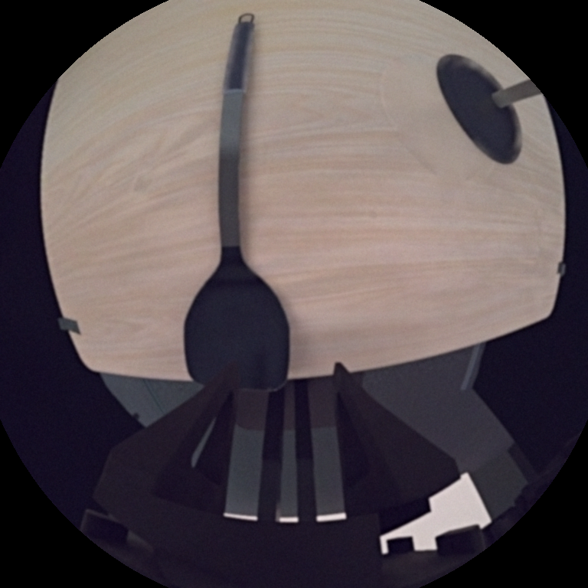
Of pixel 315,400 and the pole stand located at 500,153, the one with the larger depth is pixel 315,400.
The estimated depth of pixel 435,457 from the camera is 38 millimetres.
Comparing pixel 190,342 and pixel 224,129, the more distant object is pixel 190,342.
